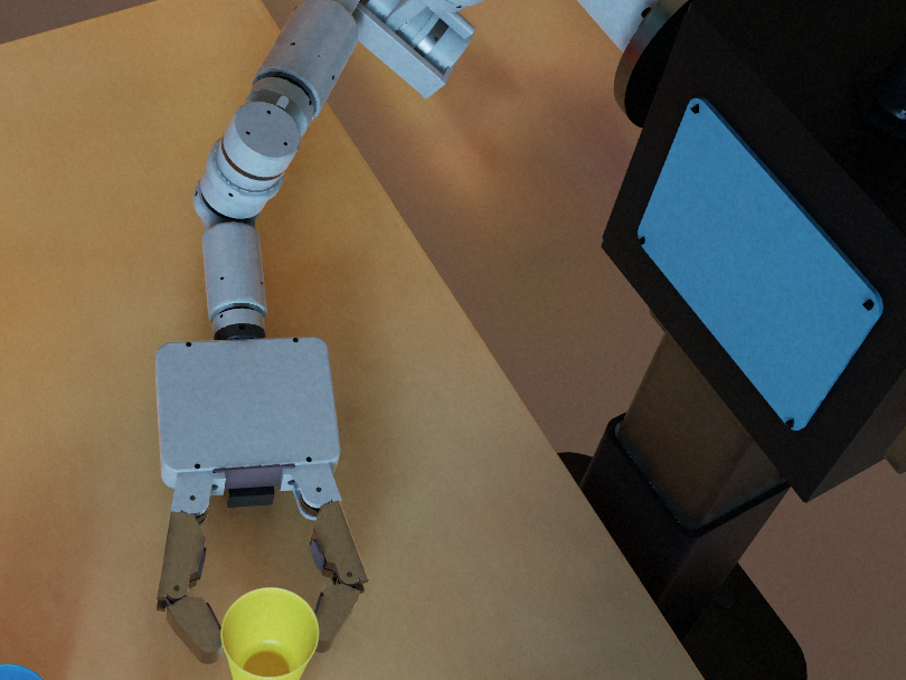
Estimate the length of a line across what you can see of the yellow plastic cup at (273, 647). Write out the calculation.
Physical span ≈ 7.9 cm
Edges: (223, 619), (306, 665)
Span in the image = √((306 − 223)² + (665 − 619)²) = 95 px
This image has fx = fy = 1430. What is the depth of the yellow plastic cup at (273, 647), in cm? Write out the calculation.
Distance from the camera = focal length × physical span / span in the image = 1430 × 7.9 / 95 = 118.9 cm
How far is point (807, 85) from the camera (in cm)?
97.5
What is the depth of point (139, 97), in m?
1.587
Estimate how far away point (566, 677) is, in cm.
127.3
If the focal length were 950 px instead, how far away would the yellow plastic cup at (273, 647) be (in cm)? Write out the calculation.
Distance from the camera = focal length × physical span / span in the image = 950 × 7.9 / 95 = 79.0 cm
